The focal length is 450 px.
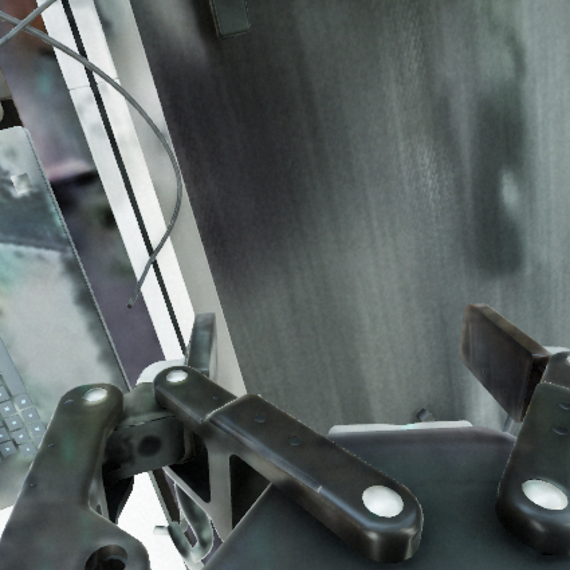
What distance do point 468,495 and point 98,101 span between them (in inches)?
25.60

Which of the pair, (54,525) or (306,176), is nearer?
(54,525)

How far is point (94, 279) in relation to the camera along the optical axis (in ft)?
2.591

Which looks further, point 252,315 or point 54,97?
point 252,315

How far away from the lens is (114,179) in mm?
615

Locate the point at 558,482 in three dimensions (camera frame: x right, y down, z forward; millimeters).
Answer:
(42, 31, 74)

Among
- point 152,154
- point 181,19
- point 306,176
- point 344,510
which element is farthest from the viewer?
point 306,176

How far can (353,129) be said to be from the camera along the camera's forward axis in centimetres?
132.2

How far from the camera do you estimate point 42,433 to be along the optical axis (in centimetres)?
50.5

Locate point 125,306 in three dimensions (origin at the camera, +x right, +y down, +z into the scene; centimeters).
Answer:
(-29.9, 4.0, 82.1)

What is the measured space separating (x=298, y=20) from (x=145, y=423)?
4.299ft

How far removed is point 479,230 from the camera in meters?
1.561

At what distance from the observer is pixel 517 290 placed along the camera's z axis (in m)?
1.688

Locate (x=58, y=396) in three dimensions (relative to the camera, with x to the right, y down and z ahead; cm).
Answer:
(-25.9, 12.7, 49.9)

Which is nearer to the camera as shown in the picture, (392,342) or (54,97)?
(54,97)

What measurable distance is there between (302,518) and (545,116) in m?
1.756

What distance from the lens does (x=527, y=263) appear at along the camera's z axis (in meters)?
1.667

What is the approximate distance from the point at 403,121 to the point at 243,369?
901mm

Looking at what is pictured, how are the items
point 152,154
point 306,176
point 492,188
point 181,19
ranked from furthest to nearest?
point 492,188, point 306,176, point 181,19, point 152,154

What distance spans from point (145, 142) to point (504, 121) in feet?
4.118

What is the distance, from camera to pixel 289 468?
75 millimetres

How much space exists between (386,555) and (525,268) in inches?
71.29

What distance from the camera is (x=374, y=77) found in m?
1.297
